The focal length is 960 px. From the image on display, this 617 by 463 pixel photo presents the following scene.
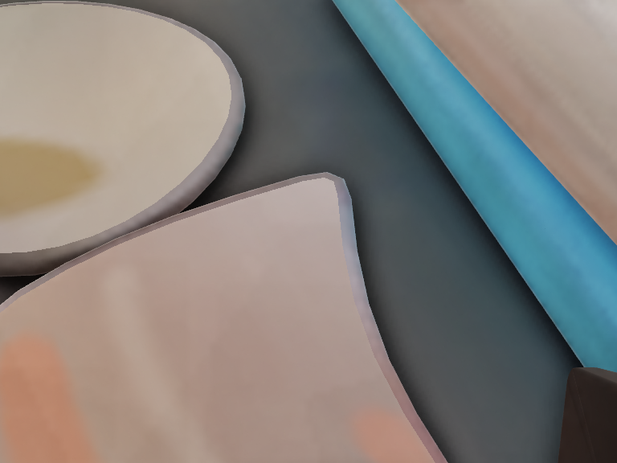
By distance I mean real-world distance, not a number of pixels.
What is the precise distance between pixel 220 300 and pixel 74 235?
0.023 m

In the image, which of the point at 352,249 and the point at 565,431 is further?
the point at 352,249

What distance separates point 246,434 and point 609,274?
0.150 feet

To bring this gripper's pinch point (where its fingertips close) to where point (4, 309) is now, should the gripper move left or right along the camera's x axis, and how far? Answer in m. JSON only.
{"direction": "left", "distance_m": 0.028}

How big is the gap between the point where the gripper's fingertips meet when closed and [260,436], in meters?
0.019

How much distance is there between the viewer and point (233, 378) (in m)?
0.118

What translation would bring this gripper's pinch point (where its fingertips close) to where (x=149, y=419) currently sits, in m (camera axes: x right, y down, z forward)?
(-0.007, 0.003, 0.018)

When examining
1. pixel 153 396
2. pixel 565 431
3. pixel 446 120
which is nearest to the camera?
pixel 565 431

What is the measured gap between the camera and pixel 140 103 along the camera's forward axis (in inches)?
5.79

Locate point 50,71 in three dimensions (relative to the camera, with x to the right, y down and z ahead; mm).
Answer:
(-41, -25, 151)

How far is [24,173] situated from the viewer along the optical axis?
0.138 meters

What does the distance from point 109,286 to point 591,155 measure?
0.064 meters

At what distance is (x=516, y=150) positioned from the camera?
120 millimetres

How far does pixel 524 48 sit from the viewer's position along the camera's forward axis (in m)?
0.098

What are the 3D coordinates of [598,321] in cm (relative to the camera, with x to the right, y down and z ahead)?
(3.4, 1.1, 11.4)

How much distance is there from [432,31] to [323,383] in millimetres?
44

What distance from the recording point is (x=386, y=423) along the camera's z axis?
11.4 centimetres

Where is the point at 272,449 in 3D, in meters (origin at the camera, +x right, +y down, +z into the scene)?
(-0.004, 0.025, 0.112)

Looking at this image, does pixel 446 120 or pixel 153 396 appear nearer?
pixel 153 396

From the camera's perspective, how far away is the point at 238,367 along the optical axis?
11.9cm

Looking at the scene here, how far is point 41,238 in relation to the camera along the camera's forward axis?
131 millimetres

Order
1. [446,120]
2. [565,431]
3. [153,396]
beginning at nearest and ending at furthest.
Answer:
[565,431]
[153,396]
[446,120]

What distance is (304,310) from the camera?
0.407 feet

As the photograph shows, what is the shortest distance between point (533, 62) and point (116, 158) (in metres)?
0.066

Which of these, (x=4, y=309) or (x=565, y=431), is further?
(x=4, y=309)
